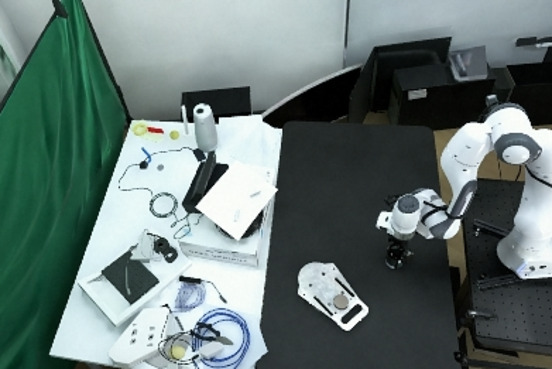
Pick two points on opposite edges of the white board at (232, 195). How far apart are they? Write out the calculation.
Physical size ≈ 21.1 cm
Endpoints: (216, 182), (256, 214)
Size in pixels = √((256 − 216)² + (214 − 182)²) = 51 px
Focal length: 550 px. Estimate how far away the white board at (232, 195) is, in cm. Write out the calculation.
Distance = focal length × physical size ÷ size in pixels = 550 × 21.1 ÷ 51 = 227.5 cm
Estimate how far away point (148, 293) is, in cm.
218.0
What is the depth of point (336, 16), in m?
3.099
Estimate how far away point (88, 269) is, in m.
2.351
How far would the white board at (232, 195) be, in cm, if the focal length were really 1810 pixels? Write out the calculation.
Distance = focal length × physical size ÷ size in pixels = 1810 × 21.1 ÷ 51 = 748.8 cm
